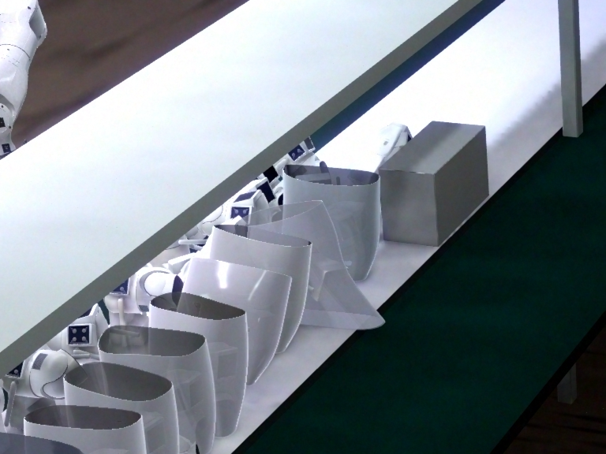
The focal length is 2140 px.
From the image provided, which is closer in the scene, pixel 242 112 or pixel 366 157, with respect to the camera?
pixel 242 112

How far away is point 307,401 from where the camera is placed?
4114mm

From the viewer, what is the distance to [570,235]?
472.8 centimetres

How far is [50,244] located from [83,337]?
0.622 metres

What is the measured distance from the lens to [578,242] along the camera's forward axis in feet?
15.386

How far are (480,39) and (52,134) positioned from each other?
2.213m

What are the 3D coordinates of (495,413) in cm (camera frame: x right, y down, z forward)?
(36.1, 34.9, 400.8)

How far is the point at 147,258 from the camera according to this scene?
11.445 ft

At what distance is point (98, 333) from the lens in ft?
13.454

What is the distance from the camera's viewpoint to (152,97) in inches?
161.98

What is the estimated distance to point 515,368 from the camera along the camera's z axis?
4.168m

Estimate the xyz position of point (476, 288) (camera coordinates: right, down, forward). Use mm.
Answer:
(367, 129, 4518)

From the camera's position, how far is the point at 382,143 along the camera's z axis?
492.7 cm

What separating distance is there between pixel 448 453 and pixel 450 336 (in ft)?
1.566

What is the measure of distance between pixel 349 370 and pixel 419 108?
140.4cm

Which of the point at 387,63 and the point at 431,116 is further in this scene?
the point at 431,116

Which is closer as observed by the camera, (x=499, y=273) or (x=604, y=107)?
(x=499, y=273)

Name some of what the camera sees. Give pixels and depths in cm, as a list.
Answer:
- grey box [435,185]: 461.2 cm
